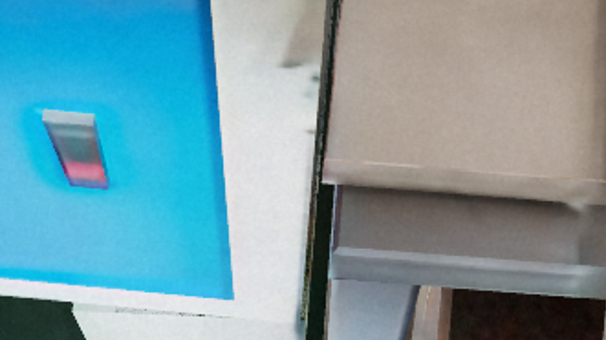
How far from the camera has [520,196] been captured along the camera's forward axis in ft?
1.42

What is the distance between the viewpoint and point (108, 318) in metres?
0.87

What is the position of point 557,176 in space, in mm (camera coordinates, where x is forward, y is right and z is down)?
(415, 79, 2)

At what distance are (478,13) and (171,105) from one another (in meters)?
0.17

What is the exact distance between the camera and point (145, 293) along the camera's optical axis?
837 mm

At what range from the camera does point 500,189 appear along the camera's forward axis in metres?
0.43

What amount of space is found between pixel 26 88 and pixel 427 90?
206 mm

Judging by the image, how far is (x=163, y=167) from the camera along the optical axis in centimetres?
62.9

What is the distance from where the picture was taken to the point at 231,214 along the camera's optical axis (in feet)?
2.25

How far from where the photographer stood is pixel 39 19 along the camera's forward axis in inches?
19.74

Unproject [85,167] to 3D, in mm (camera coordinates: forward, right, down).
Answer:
(624, -101, -1)

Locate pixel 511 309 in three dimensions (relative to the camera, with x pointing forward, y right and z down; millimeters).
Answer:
(873, 137, 92)

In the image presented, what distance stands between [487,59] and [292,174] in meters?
0.21

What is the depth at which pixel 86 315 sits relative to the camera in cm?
87.1

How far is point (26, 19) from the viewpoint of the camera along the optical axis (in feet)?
1.65
